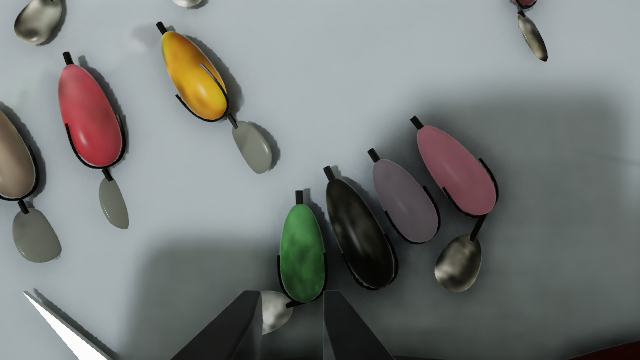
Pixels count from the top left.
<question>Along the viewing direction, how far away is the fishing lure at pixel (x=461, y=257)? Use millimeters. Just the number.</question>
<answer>144</answer>
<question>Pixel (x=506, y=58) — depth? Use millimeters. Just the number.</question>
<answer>152</answer>
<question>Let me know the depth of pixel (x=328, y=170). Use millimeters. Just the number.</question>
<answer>144</answer>
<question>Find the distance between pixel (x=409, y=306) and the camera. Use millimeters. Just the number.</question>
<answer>146</answer>
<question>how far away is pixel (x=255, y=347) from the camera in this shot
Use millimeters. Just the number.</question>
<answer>105</answer>
